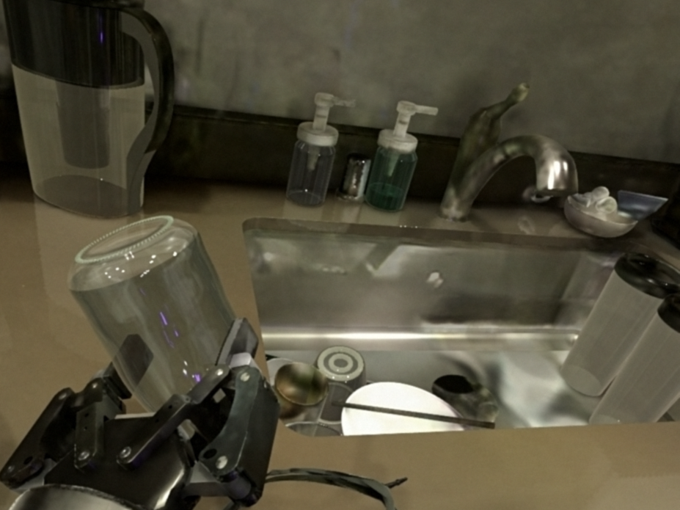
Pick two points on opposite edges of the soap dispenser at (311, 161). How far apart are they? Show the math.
Actual span ≈ 16.4 cm
Edge pixels: (298, 203), (333, 96)
Span in the image = √((333 - 298)² + (203 - 96)²) = 113 px
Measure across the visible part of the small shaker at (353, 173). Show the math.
Actual span ≈ 8.0 cm
Edge pixels: (348, 202), (358, 152)
Span in the image = √((358 - 348)² + (202 - 152)²) = 51 px
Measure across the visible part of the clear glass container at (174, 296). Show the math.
Actual span ≈ 7.2 cm
Edge pixels: (99, 341), (217, 271)
Span in the image = √((217 - 99)² + (341 - 271)²) = 137 px
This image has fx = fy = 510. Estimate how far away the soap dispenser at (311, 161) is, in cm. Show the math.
Depth = focal length · actual span / span in the image = 510 · 16.4 / 113 = 74.0 cm
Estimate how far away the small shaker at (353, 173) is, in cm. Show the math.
Depth = focal length · actual span / span in the image = 510 · 8.0 / 51 = 80.0 cm
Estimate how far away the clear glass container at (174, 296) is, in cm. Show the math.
Depth = focal length · actual span / span in the image = 510 · 7.2 / 137 = 26.8 cm
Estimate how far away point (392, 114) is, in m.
0.834
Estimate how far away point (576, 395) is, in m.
0.876
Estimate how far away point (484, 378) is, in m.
0.873
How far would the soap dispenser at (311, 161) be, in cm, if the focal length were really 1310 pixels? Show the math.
Depth = focal length · actual span / span in the image = 1310 · 16.4 / 113 = 190.1 cm
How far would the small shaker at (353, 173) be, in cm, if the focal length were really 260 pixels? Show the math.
Depth = focal length · actual span / span in the image = 260 · 8.0 / 51 = 40.8 cm
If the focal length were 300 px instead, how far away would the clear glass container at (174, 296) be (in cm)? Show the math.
Depth = focal length · actual span / span in the image = 300 · 7.2 / 137 = 15.8 cm
